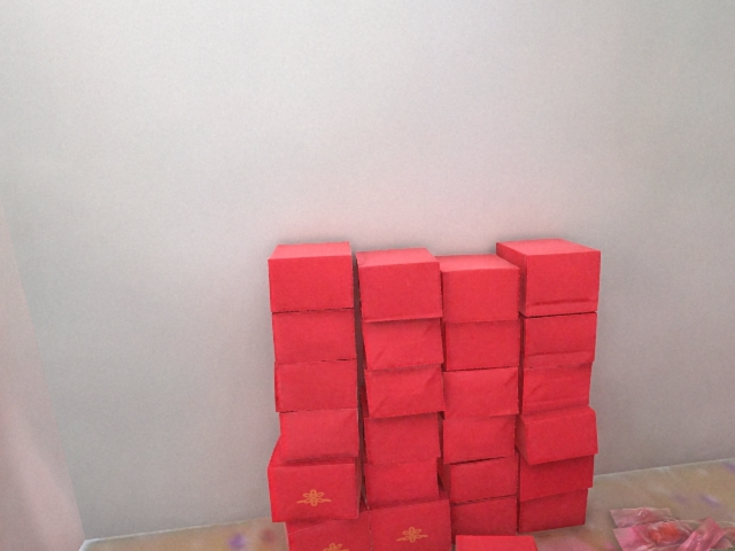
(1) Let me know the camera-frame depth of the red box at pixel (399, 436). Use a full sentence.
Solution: The image puts the red box at pixel (399, 436) at a depth of 41.8 cm.
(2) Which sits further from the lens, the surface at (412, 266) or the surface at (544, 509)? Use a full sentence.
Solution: Out of the surface at (544, 509) and the surface at (412, 266), the one further from the camera is the surface at (544, 509).
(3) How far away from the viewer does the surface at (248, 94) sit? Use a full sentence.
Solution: In camera coordinates, the surface at (248, 94) has a depth of 39.9 cm.
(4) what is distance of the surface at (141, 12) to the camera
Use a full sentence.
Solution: Judging by eye, the surface at (141, 12) is 37.5 cm from the camera.
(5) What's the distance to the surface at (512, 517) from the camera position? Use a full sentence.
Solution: The surface at (512, 517) appears at a camera distance of 45.5 cm.
